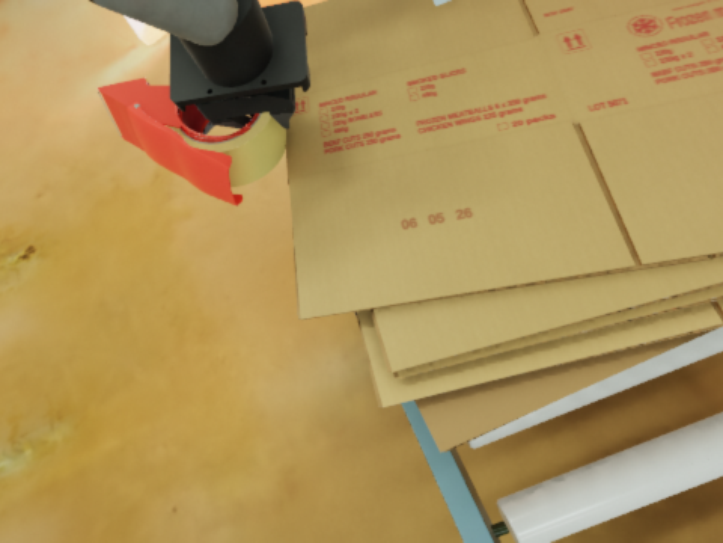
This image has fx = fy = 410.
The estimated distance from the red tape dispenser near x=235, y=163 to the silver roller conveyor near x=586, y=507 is 0.469 metres.
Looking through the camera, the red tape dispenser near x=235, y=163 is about 0.346 metres away.
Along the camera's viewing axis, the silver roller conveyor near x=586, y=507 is 0.431 metres out.
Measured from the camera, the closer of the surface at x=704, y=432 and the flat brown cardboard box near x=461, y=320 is the flat brown cardboard box near x=461, y=320.
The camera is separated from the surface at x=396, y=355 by 0.305 metres.
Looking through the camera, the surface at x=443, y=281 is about 0.316 metres away.
